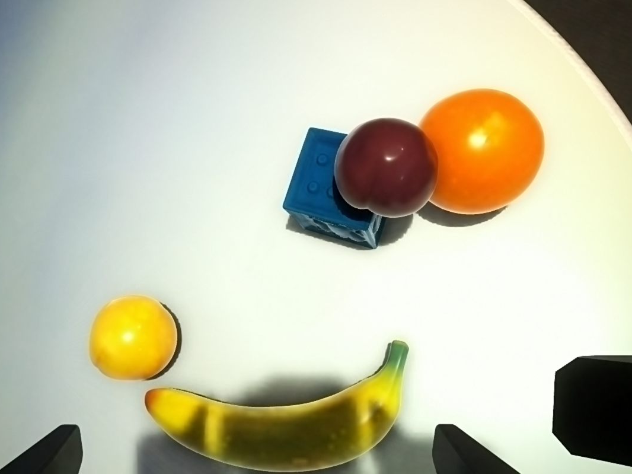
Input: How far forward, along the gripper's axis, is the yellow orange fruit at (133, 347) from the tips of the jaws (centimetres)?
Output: ~17.4 cm
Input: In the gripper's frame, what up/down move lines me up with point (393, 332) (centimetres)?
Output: down by 6.7 cm
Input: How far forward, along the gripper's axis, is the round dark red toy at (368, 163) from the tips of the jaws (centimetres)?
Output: ~13.4 cm
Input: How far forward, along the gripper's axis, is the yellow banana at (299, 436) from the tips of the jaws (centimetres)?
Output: ~12.9 cm
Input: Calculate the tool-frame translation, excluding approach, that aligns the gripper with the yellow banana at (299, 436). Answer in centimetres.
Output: right by 2.4 cm, down by 10.9 cm
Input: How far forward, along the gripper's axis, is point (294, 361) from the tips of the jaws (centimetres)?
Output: ~18.3 cm
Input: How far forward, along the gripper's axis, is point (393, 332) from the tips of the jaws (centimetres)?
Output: ~17.5 cm
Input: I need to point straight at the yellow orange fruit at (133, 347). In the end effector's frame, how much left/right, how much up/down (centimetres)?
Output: left by 8.1 cm, down by 7.8 cm
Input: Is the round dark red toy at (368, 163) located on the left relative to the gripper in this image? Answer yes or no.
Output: no
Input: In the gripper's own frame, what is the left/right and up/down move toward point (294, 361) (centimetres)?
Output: right by 2.5 cm, down by 9.4 cm
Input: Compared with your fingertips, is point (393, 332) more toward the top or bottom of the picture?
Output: top
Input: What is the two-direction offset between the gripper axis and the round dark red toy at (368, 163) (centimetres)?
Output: right by 5.4 cm, up by 4.7 cm
